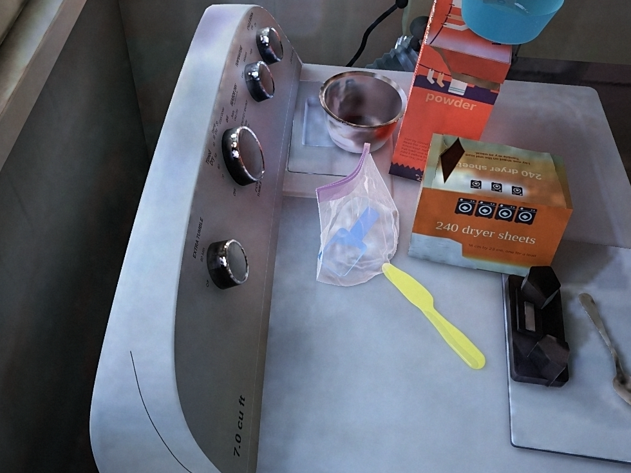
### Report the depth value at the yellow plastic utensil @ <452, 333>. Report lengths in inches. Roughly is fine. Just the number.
29

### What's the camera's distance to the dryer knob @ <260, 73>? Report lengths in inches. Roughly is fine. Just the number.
32

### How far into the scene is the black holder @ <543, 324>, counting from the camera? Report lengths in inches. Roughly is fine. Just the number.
29

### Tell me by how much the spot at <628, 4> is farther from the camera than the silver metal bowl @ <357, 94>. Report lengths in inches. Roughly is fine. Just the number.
7

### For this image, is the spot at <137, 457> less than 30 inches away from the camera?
Yes.

